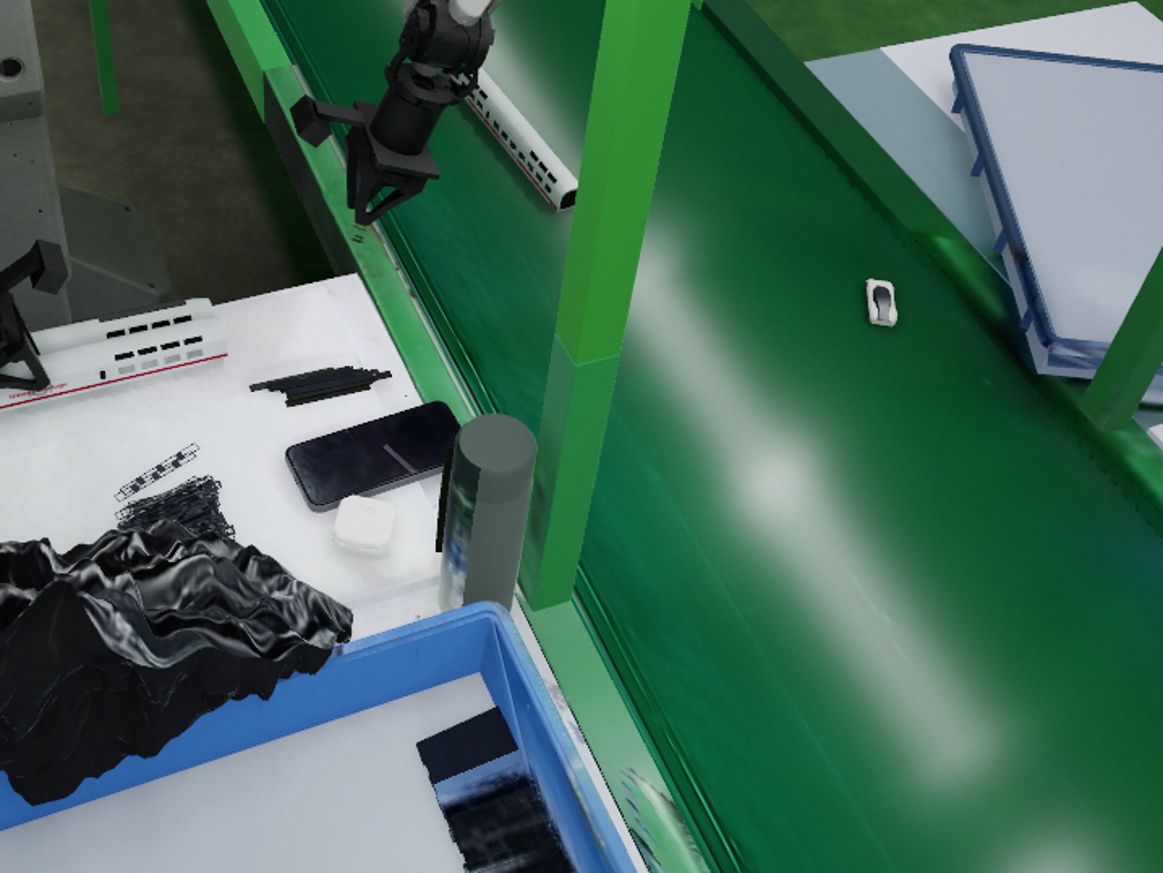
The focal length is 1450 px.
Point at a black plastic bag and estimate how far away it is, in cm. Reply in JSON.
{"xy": [54, 715], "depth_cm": 103.1}
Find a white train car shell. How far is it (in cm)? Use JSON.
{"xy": [65, 373], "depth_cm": 135.6}
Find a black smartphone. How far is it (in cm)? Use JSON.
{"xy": [350, 459], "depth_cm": 135.2}
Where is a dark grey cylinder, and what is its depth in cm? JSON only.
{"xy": [493, 551], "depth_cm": 117.6}
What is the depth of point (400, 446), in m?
1.369
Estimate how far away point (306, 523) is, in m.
1.308
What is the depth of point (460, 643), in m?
1.189
